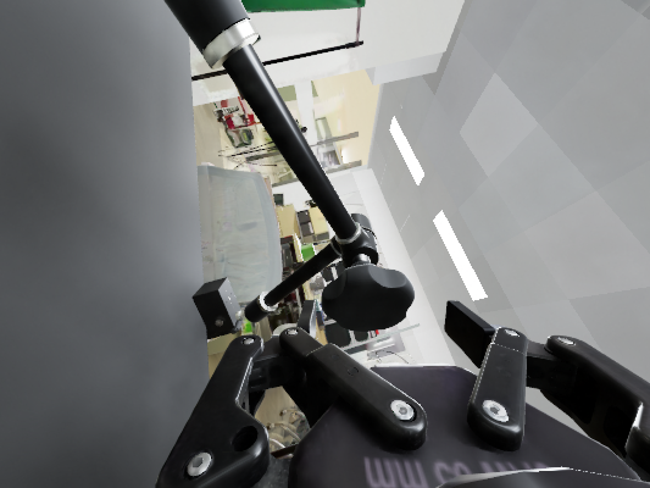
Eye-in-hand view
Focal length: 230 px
Pixel (249, 33) — depth, in mm?
Answer: about 117 millimetres
Checking: how far is pixel (93, 450) from my camera right now, in mm?
Answer: about 157 millimetres
How far does pixel (112, 186) lie from the point of view of this shot, in mm?
Answer: about 233 millimetres
Which is at a greater distance from the camera, pixel (78, 122) or pixel (254, 410)?
Answer: pixel (78, 122)
how far away is pixel (16, 50) from the camera in this shot
Report lengths in mm.
Answer: about 179 millimetres
How far off is pixel (187, 305) from whoever took this picture, in mm?
Answer: about 298 millimetres
